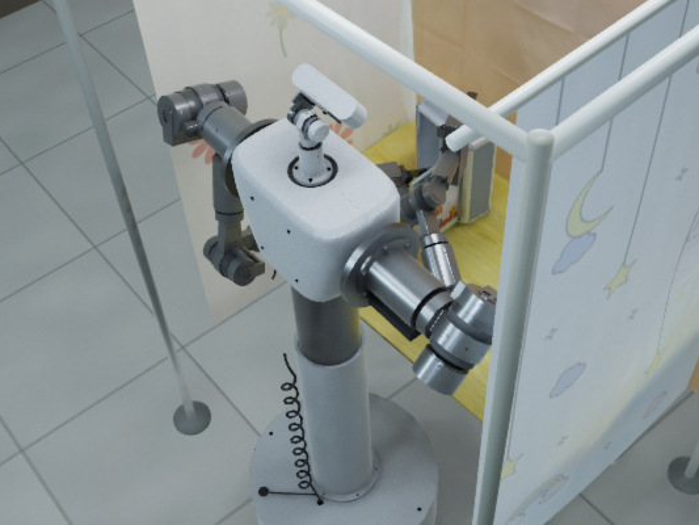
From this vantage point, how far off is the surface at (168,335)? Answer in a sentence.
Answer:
Measured from the camera, the surface at (168,335) is 267 centimetres away.
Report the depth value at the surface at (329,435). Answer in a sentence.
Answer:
From the lens, the surface at (329,435) is about 229 centimetres away.
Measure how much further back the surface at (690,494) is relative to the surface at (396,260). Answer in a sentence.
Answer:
With the surface at (396,260) set to zero depth, the surface at (690,494) sits at 113 centimetres.
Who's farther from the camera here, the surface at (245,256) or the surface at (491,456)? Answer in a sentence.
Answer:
Between the surface at (491,456) and the surface at (245,256), the one that lies farther from the camera is the surface at (245,256).
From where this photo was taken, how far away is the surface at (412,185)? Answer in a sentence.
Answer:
Looking through the camera, the surface at (412,185) is about 225 centimetres away.
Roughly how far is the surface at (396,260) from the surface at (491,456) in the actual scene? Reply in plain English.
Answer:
Straight-line distance, the surface at (396,260) to the surface at (491,456): 39 centimetres.
